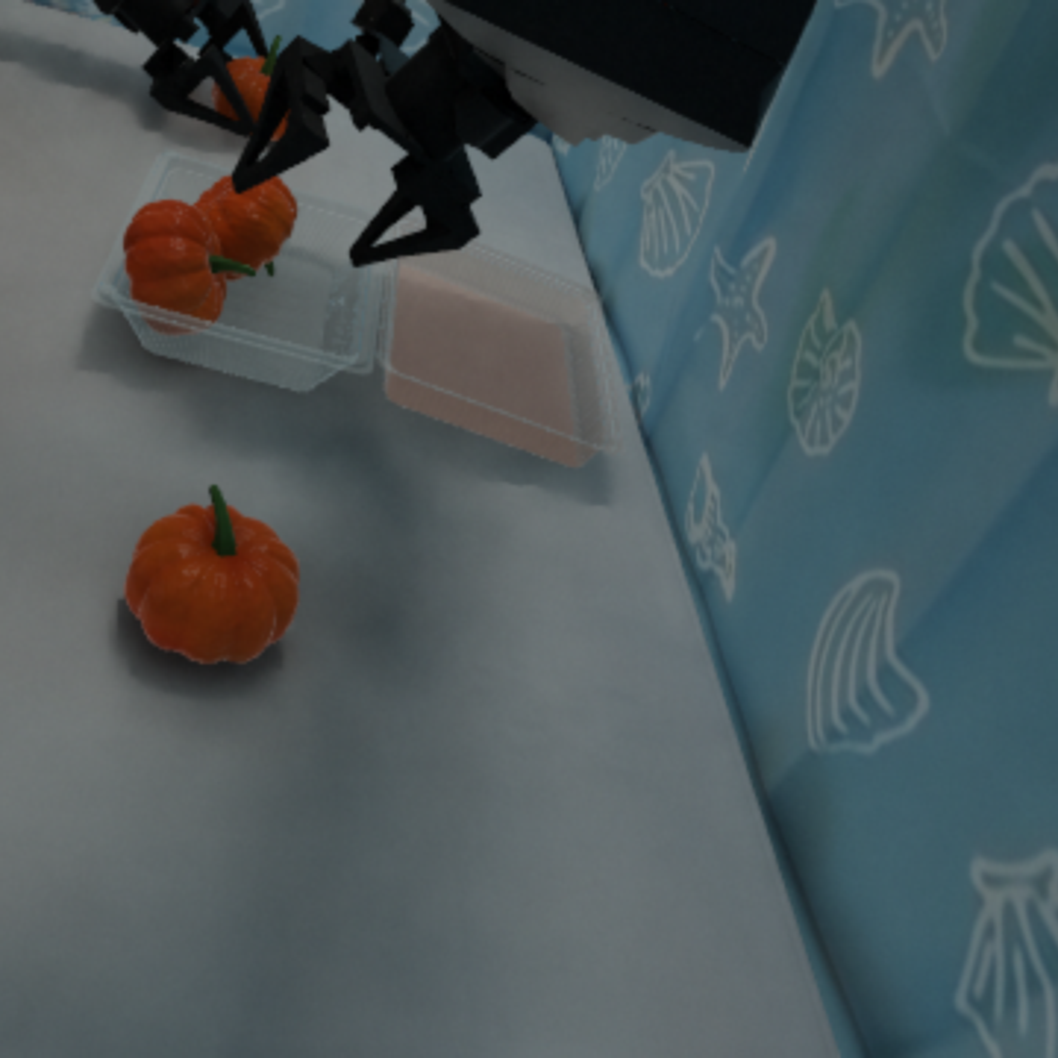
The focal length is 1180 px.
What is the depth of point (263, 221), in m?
0.82
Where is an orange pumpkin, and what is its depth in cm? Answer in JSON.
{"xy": [177, 257], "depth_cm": 74.3}
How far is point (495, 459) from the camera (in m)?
0.81
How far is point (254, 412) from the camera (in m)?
0.77
